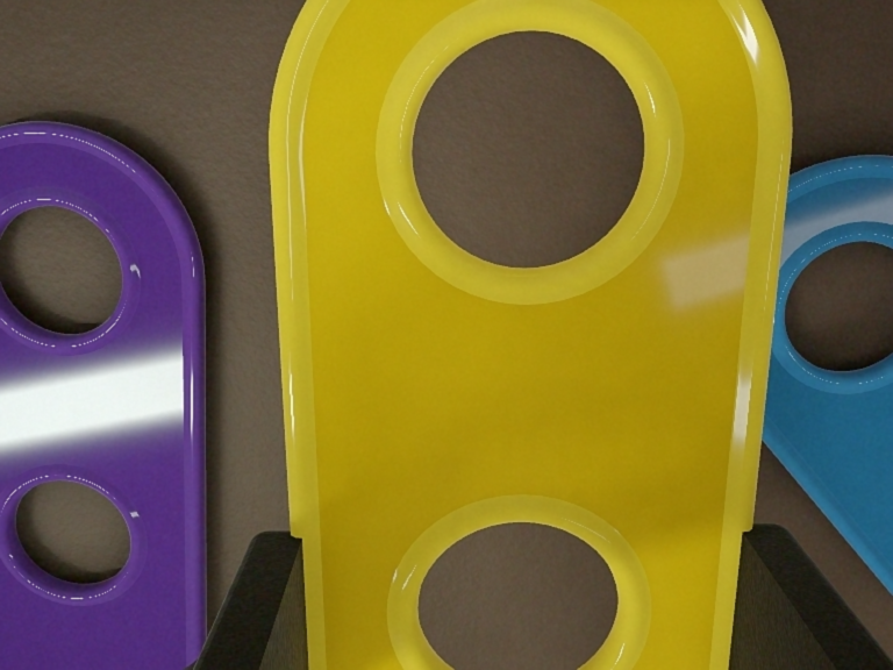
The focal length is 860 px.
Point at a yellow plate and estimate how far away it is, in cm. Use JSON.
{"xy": [597, 371], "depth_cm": 9.2}
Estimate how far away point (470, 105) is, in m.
0.15
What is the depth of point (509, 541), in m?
0.17
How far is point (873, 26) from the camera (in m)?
0.14
